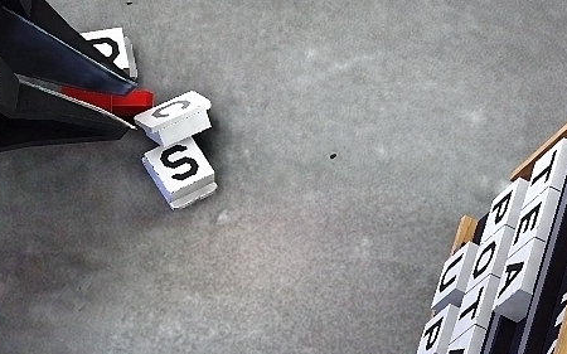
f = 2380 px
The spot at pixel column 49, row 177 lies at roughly 102 cm from the camera.
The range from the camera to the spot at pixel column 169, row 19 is 107 cm.
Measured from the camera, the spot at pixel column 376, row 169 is 103 cm away.
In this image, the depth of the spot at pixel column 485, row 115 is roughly 105 cm.
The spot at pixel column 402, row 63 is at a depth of 106 cm.
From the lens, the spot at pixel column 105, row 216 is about 101 cm away.
